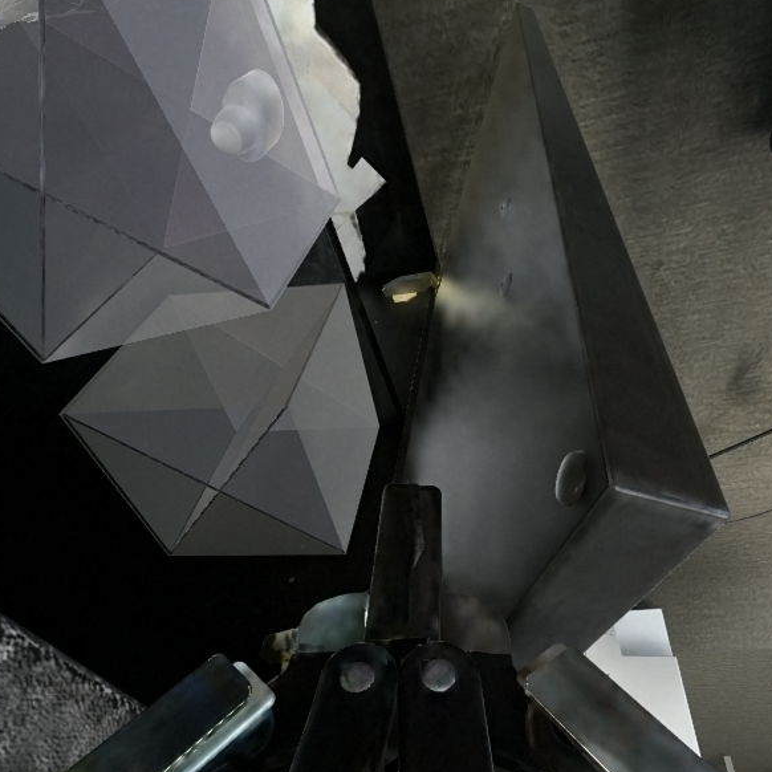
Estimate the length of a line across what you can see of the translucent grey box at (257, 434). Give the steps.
Real span ~ 21.1 cm
Endpoints: (104, 473), (373, 406)
Span in the image = sqrt((373 - 104)**2 + (473 - 406)**2) = 277 px
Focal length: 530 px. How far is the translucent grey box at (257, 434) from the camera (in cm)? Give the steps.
Depth = focal length * real span / span in the image = 530 * 21.1 / 277 = 40.4 cm
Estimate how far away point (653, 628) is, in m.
1.518
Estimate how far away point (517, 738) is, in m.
0.077
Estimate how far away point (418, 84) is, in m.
0.728
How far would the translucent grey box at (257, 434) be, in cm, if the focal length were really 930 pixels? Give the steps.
Depth = focal length * real span / span in the image = 930 * 21.1 / 277 = 70.8 cm
